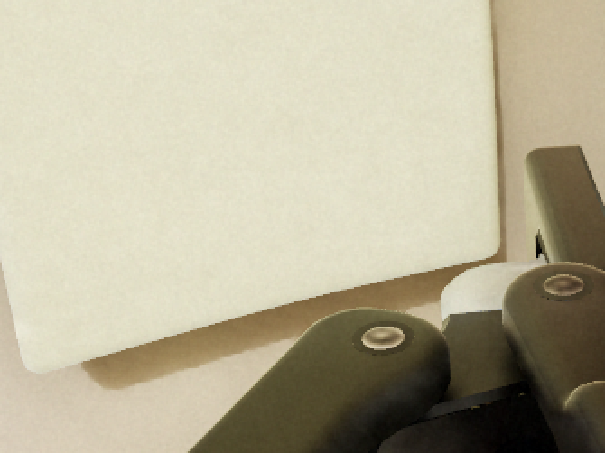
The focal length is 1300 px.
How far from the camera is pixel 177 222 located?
16.7 centimetres

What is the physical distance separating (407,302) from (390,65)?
5.4cm

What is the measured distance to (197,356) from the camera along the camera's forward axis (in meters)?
0.20

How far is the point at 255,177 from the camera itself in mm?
167

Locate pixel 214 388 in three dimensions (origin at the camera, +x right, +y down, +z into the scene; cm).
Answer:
(-1.4, 2.5, 20.5)

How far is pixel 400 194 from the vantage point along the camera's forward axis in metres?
0.17

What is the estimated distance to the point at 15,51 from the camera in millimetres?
152

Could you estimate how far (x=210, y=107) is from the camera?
0.531ft

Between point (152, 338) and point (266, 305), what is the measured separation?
16 mm

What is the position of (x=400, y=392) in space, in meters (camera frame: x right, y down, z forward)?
(0.009, 0.015, 0.114)

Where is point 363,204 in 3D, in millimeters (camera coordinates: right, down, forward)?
(8, -3, 173)

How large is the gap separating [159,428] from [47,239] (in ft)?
0.17

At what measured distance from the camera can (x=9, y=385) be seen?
196 mm

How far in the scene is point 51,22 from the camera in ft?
0.50

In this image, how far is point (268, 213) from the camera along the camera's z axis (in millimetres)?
170
